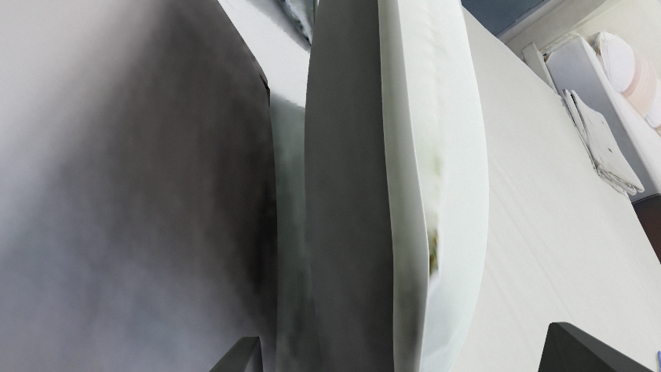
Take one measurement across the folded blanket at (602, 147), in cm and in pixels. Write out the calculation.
Physical size ≈ 35.8 cm
Edges: (571, 90), (621, 180)
Size in the image = √((621 − 571)² + (180 − 90)²) = 103 px
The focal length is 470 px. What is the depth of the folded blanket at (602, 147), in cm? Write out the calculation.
Distance from the camera = focal length × physical size / size in the image = 470 × 35.8 / 103 = 163.4 cm
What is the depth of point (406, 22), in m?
0.11
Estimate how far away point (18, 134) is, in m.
0.15
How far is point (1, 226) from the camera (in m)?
0.14
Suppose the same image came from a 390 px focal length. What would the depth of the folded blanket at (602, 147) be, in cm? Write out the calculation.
Distance from the camera = focal length × physical size / size in the image = 390 × 35.8 / 103 = 135.6 cm
